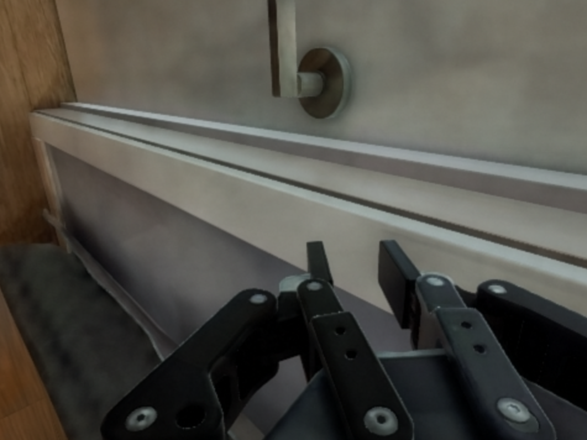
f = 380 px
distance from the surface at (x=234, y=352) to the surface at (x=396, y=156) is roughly 0.237 meters
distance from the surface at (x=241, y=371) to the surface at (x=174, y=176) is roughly 0.334 meters
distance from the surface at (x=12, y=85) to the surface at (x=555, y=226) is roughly 1.182 meters
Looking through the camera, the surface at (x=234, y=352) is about 0.101 meters away.
